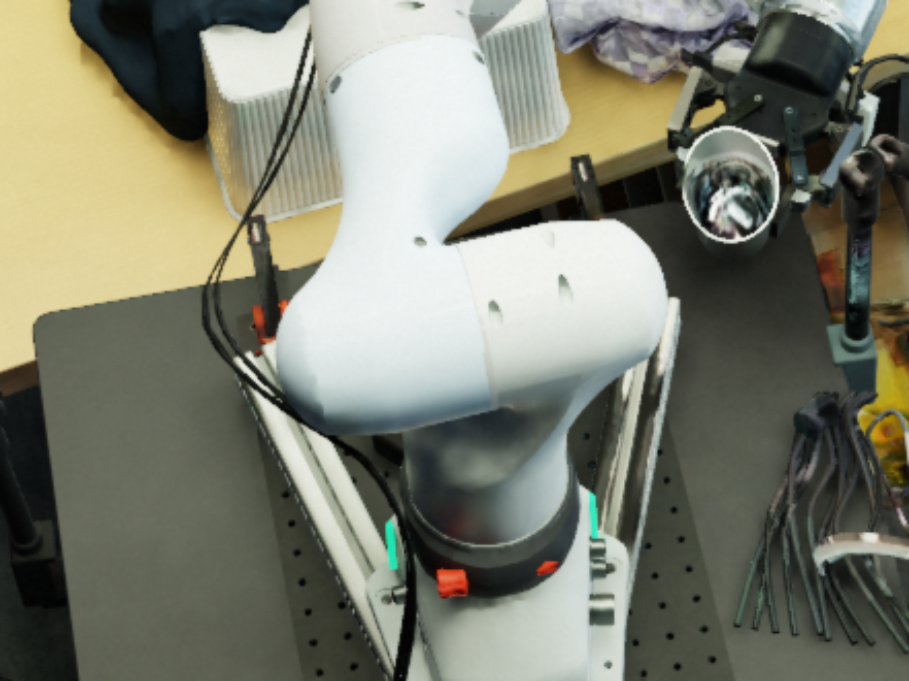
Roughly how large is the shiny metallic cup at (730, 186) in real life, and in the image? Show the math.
True span: about 9.9 cm
Edges: (730, 127), (730, 259)
Span in the image = 259 - 127 = 132 px
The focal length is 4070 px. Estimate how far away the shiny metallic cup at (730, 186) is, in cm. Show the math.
Distance from the camera = focal length * true span / span in the image = 4070 * 9.9 / 132 = 305.2 cm
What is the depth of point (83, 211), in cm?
334.2
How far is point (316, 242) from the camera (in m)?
3.31
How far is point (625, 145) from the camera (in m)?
3.35
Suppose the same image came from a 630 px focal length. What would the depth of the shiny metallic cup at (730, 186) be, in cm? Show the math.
Distance from the camera = focal length * true span / span in the image = 630 * 9.9 / 132 = 47.2 cm
